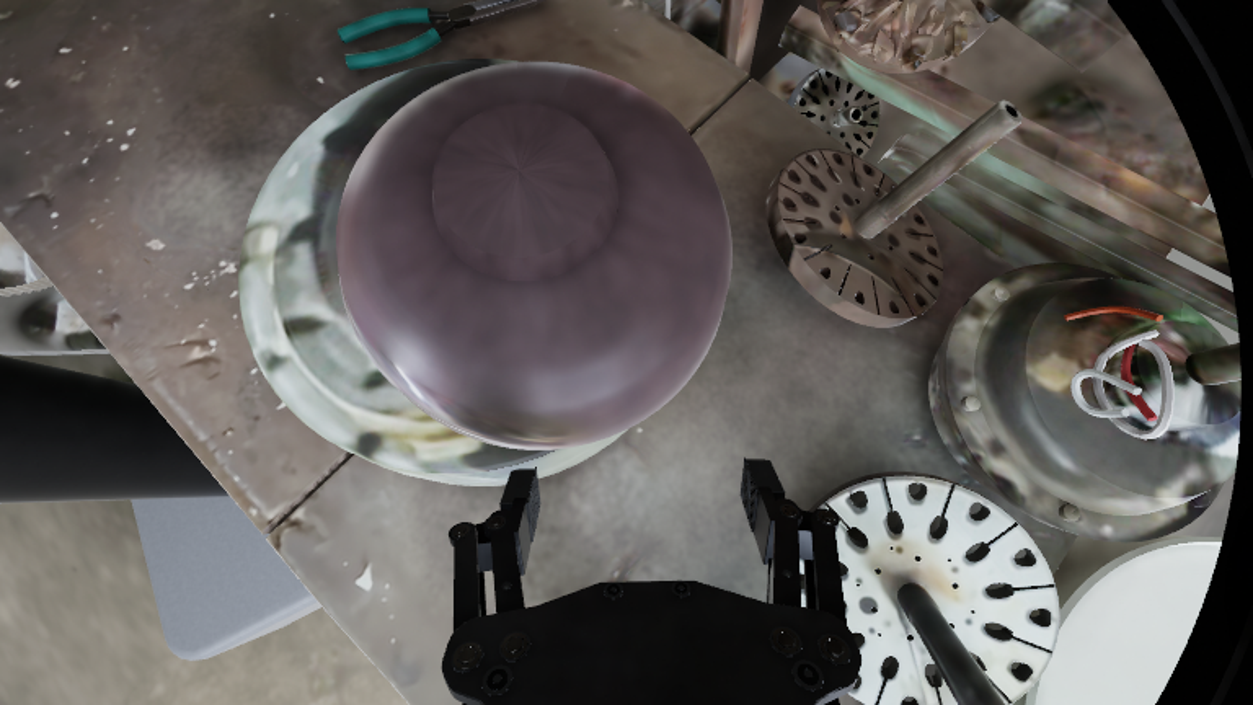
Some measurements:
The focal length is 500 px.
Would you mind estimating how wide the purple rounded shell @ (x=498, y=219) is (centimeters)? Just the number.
16
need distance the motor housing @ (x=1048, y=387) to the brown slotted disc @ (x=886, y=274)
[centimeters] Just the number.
11
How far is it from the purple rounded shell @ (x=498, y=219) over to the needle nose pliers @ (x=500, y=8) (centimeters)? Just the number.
35
